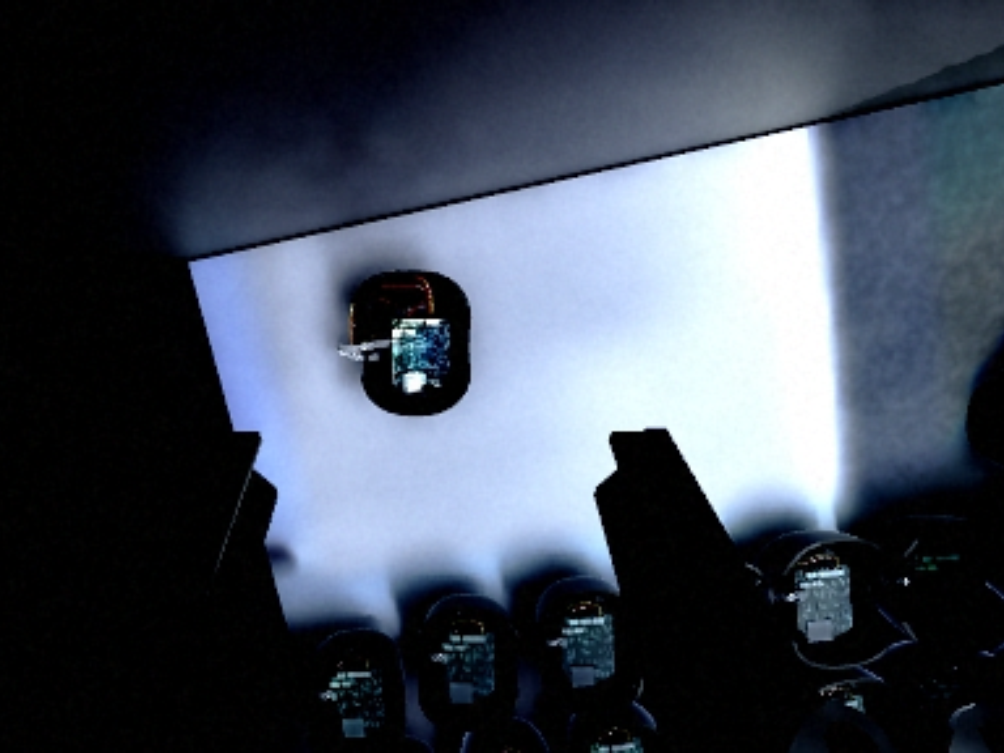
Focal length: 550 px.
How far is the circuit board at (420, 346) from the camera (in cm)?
34.6
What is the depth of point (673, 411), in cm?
38.1
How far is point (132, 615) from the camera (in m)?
0.085
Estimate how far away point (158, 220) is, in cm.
25.2
